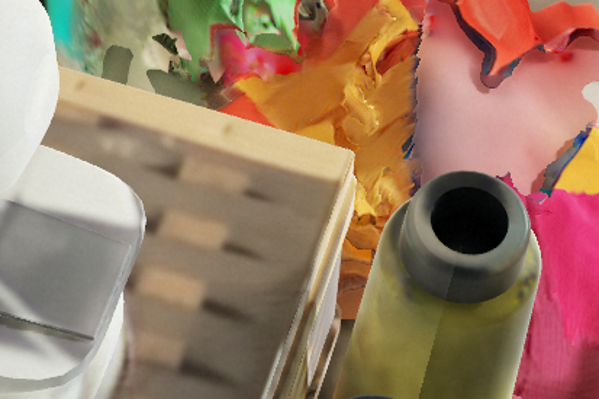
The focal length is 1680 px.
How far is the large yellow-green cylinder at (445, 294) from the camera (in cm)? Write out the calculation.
Physical span ≈ 5.6 cm
Edges: (368, 276), (530, 314)
Span in pixels = √((530 - 368)² + (314 - 276)²) = 166 px
Depth = focal length × physical span / span in pixels = 1680 × 5.6 / 166 = 56.7 cm
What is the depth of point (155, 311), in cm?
57.8
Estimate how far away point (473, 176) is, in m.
0.550
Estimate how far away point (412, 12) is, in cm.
81.6
